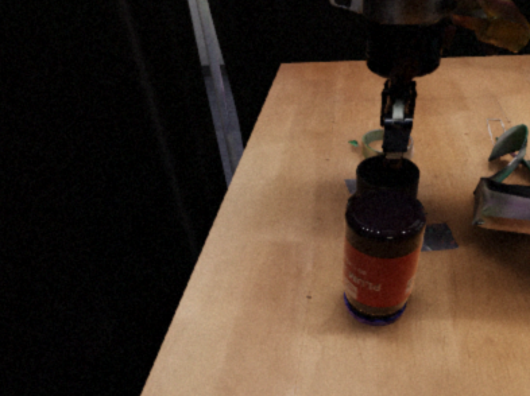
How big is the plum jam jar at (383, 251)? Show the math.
True size ~ 13.6 cm
Endpoints: (380, 320), (386, 189)
Size in the image = sqrt((386 - 380)**2 + (320 - 189)**2) = 131 px
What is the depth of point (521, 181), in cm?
59.5
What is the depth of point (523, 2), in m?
1.01
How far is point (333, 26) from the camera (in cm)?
102.7
